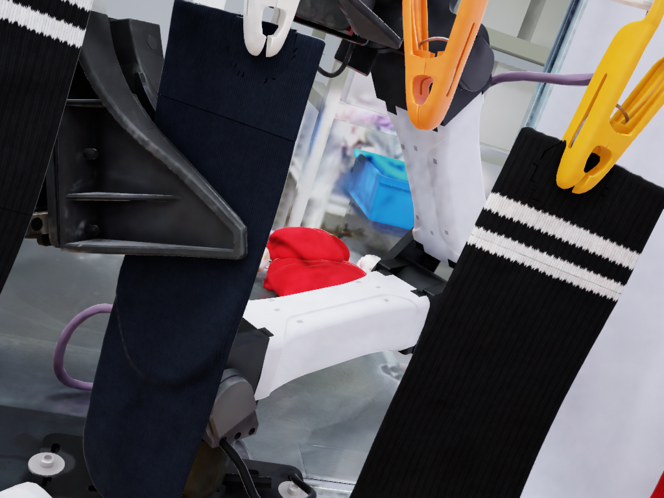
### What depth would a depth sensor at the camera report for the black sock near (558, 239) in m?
0.263 m

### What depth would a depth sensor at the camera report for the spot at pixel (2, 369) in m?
0.605 m

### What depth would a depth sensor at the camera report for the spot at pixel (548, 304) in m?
0.271 m

